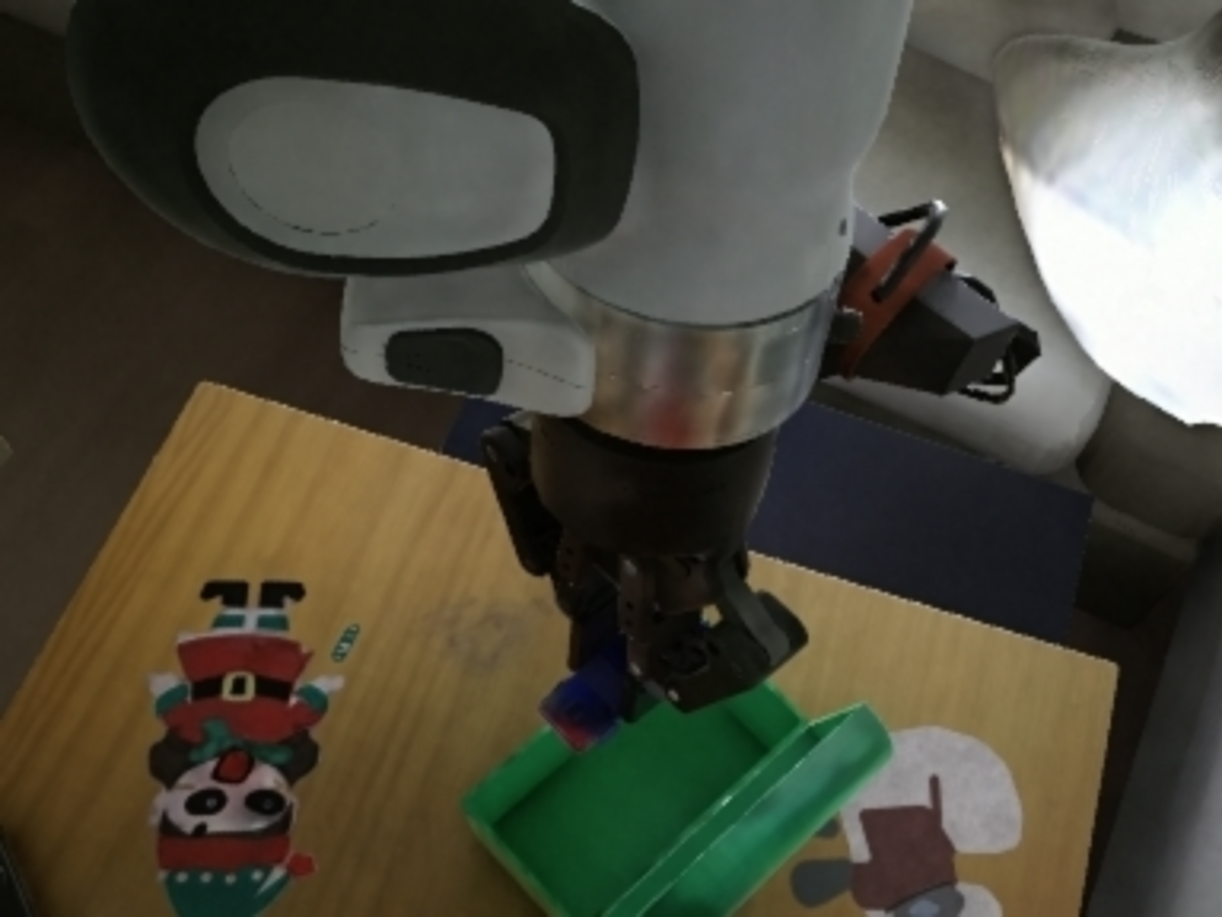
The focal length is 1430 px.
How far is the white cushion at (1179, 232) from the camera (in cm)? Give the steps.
Real size ≈ 37.1 cm
Endpoints: (1179, 38), (1179, 419)
Apparent size = 419 − 38 = 381 px
Distance from the camera = focal length × real size / apparent size = 1430 × 37.1 / 381 = 139.2 cm
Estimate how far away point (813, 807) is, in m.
0.558
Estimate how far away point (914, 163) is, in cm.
156.9
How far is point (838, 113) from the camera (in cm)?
31.4
